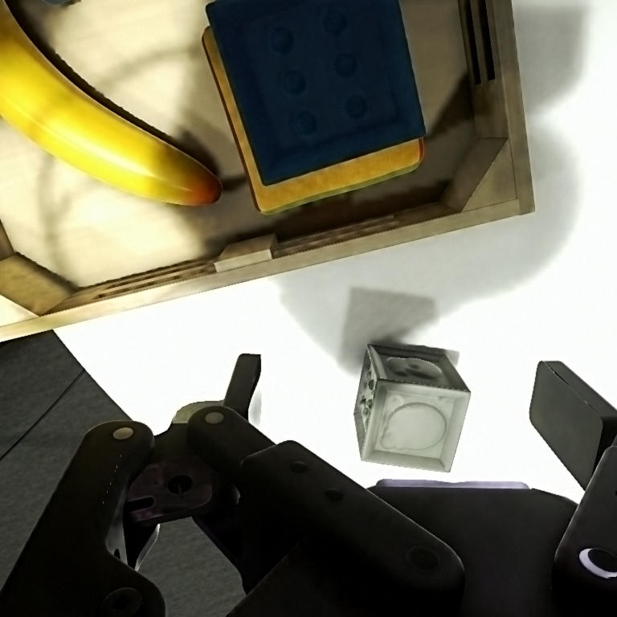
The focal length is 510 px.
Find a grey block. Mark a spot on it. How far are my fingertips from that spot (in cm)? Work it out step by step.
Where the fingertips would meet: at (391, 366), depth ≈ 17.3 cm
Grey block: at (394, 395), depth ≈ 28.7 cm
Ahead = object depth - fingertip depth = 28.7 - 17.3 = 11.4 cm
Right of the fingertips ≈ 2.0 cm
Down from the fingertips ≈ 3.0 cm
Total distance = √(ahead² + right² + down²) = √(11.4² + 2.0² + 3.0²) = 12.0 cm
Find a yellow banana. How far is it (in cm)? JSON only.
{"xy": [83, 142], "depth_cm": 25.5}
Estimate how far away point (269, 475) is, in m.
0.09
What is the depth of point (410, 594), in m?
0.07
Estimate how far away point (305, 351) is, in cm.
33.5
